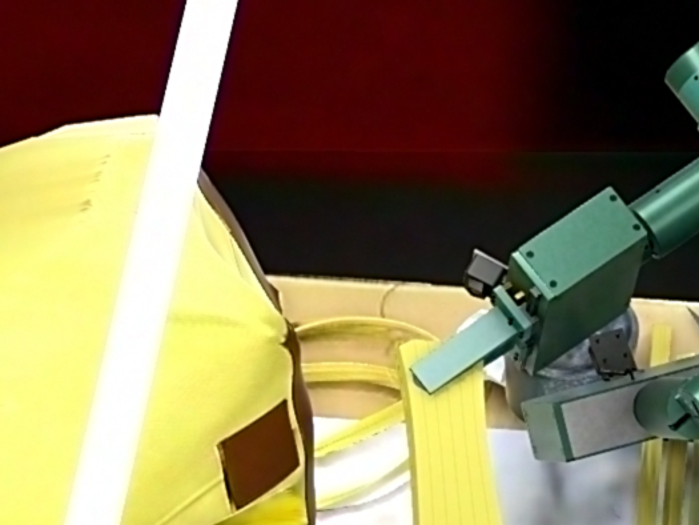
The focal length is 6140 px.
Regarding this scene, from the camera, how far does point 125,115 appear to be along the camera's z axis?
19.237 ft

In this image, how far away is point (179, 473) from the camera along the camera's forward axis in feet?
14.333

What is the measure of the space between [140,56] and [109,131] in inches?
50.53

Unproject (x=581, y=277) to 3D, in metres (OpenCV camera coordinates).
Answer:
(0.160, 0.011, 4.236)

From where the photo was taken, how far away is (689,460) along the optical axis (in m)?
4.566

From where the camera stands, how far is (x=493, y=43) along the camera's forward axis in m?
5.790

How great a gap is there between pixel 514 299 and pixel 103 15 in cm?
156.4

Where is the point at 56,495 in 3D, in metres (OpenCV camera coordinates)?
(-0.208, 0.165, 4.364)

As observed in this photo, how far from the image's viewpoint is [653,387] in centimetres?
435.8

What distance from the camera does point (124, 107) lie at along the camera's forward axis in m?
5.856

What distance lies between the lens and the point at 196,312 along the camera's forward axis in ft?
14.354

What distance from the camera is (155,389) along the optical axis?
14.323ft

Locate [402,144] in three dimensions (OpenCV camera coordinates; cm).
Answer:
(5.1, -11.3, 588.5)

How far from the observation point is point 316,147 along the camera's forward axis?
19.321ft
